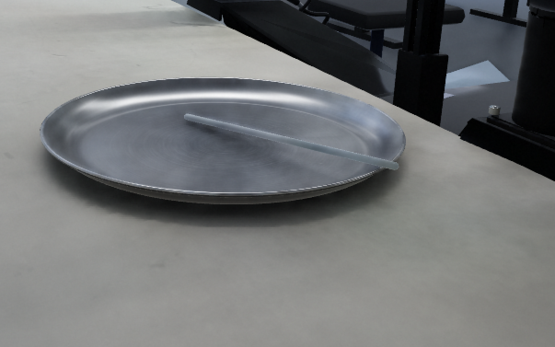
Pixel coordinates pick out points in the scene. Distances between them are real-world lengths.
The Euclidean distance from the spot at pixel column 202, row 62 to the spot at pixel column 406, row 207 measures thirty-eight centimetres.
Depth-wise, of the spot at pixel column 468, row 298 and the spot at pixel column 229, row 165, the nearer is the spot at pixel column 468, row 298.
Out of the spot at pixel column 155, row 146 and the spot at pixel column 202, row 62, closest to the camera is the spot at pixel column 155, row 146.
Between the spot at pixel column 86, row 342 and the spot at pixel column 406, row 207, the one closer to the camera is the spot at pixel column 86, row 342.
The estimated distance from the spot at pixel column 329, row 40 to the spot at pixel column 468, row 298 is seventy-one centimetres.
